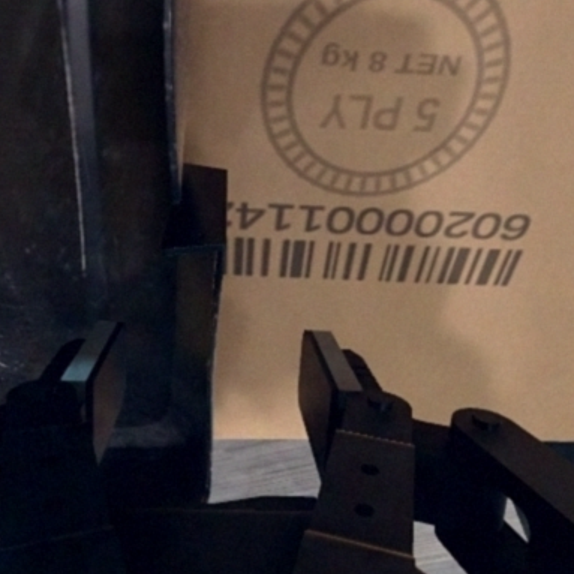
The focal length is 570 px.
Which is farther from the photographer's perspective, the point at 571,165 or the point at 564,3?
the point at 571,165

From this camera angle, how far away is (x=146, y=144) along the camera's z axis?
6.05 inches

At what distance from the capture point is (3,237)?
0.176 m

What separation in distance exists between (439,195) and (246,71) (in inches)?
2.93

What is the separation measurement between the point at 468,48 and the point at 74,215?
122 mm

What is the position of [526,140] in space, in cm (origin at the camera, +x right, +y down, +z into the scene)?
(7.2, -4.4, 17.4)

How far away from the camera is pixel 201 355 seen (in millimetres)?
203

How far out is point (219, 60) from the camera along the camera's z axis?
0.149 meters

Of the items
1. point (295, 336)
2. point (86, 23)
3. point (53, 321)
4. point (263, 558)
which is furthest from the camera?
point (295, 336)

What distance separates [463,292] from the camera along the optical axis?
8.50 inches

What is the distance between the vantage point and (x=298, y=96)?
0.519 ft

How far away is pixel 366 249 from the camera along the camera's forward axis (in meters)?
0.198

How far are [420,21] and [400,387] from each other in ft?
0.501

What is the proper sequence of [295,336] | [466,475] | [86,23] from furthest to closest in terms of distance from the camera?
[295,336], [86,23], [466,475]

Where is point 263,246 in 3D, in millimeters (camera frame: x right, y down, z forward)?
(-8, -14, 193)

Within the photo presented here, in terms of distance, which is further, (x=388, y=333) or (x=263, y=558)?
(x=388, y=333)

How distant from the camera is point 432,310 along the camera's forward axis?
22.1 centimetres

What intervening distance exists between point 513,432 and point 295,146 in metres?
0.099

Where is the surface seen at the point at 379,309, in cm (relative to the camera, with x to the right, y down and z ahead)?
(3.5, 0.8, 21.8)

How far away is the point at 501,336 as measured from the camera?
234 millimetres

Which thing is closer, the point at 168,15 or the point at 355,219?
the point at 168,15

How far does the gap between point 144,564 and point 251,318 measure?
14.8cm
